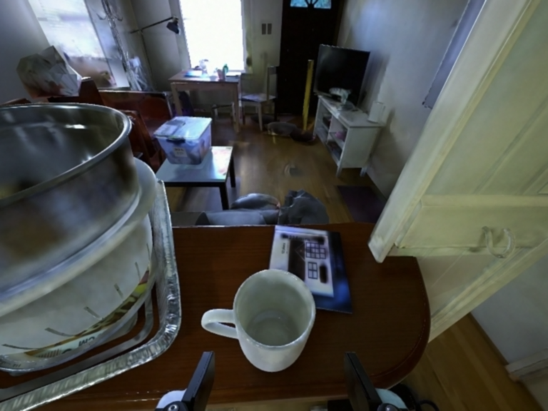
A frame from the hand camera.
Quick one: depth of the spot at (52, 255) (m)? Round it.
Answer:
0.17
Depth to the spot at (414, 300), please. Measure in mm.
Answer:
334
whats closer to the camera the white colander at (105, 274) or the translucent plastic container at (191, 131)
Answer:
white colander
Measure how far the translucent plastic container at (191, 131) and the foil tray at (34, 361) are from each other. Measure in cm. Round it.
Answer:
173
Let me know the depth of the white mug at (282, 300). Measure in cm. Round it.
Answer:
28
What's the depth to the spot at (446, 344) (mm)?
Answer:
1272
